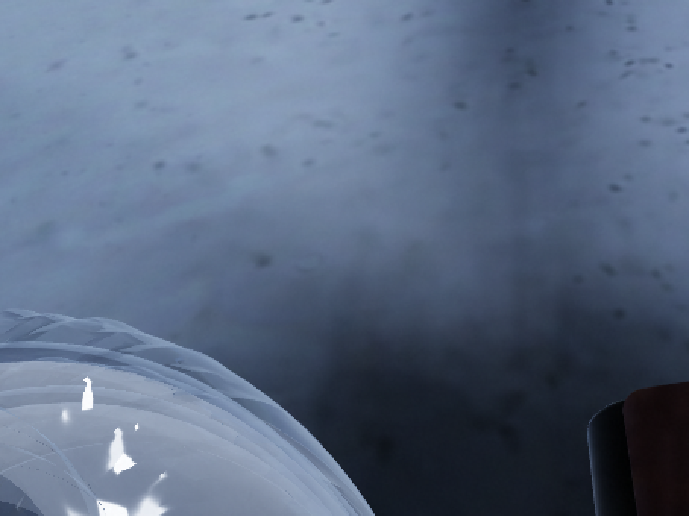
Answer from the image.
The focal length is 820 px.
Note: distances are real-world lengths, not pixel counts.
distance the spot at pixel (638, 506) to the spot at pixel (686, 389): 1.6 centimetres
the spot at pixel (638, 506) depth (from camera): 9.6 centimetres
the spot at pixel (686, 389) depth estimate: 10.2 centimetres
the spot at pixel (679, 428) depth: 10.0 centimetres
the spot at pixel (610, 515) camera distance: 10.2 centimetres
depth to the spot at pixel (635, 451): 10.0 centimetres
